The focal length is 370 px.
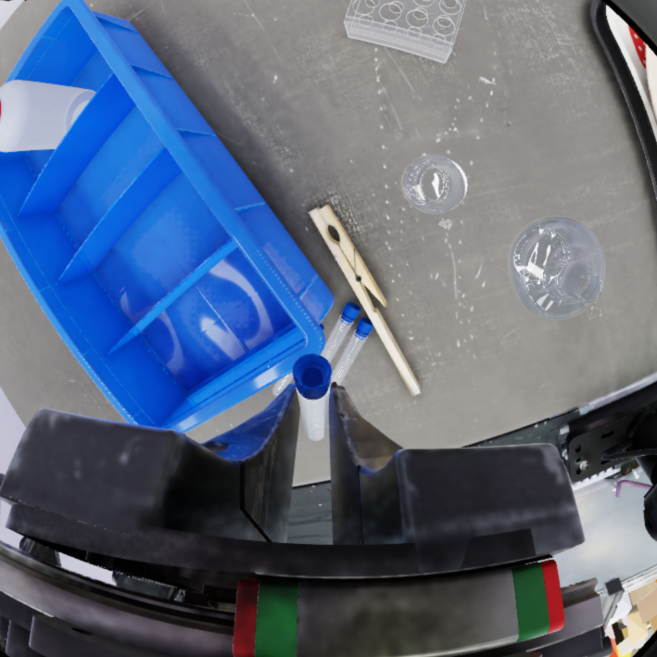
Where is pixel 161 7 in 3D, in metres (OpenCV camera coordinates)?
(-0.151, -0.289, 0.217)

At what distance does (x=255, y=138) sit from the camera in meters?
0.260

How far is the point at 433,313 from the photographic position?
0.295 meters

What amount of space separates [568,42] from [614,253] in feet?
0.606

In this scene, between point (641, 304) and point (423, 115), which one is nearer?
point (423, 115)

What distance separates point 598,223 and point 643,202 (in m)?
0.056

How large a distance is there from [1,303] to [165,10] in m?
0.431

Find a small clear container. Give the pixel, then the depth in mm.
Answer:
[435,180], 247 mm

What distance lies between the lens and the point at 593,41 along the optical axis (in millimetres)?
178

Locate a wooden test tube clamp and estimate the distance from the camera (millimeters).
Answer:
(349, 251), 272 millimeters

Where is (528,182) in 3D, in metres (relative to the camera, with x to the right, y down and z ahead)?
(0.155, -0.114, 0.240)

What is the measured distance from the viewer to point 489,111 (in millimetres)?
225

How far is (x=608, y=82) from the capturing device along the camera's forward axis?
190mm

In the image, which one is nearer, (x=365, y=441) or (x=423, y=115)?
(x=365, y=441)

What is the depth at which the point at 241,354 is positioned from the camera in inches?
12.93

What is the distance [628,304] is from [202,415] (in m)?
0.383

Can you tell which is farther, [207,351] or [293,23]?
[207,351]

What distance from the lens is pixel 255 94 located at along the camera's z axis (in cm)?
24.5

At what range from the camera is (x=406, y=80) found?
22.6cm

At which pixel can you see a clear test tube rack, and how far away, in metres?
[415, 40], 0.189 metres

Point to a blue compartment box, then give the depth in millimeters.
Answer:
[235,309], 312 millimeters
